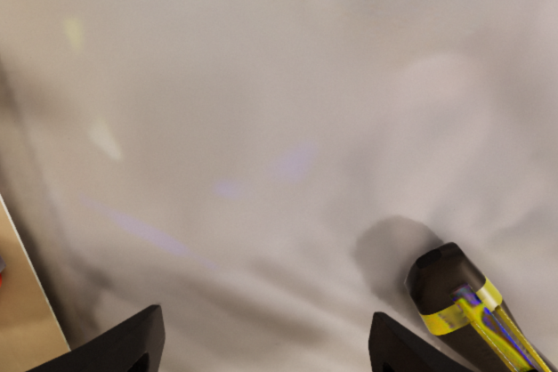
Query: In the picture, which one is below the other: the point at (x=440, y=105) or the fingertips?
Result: The fingertips
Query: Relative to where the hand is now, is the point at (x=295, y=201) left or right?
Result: Right
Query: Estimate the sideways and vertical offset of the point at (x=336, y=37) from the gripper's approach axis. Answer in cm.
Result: 2.3 cm to the right / 8.2 cm up
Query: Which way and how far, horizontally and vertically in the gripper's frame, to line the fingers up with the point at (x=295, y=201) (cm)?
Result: 1.1 cm to the right / 1.6 cm up
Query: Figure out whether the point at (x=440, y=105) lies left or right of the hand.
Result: Right
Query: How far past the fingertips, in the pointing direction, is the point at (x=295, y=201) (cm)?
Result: 6.5 cm
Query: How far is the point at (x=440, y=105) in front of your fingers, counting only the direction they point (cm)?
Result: 6.2 cm
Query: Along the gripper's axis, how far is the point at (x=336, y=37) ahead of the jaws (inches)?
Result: 2.3 in
